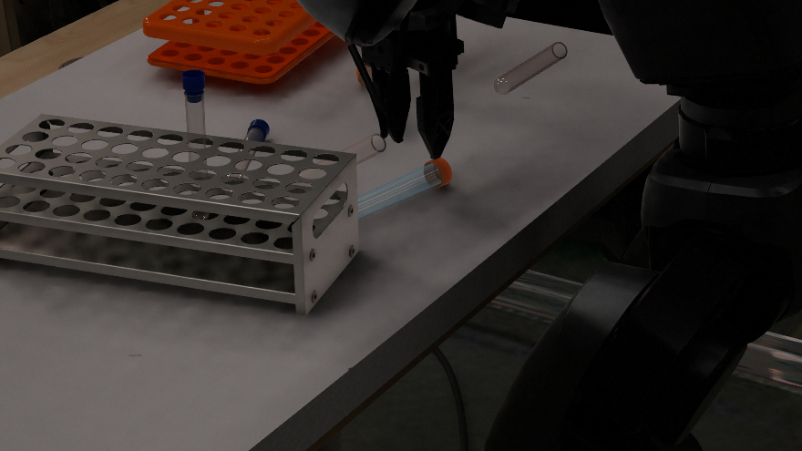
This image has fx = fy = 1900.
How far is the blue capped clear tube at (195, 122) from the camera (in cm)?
136.2
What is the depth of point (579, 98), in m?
1.543
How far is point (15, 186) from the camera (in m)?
1.351
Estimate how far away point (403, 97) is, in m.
1.377
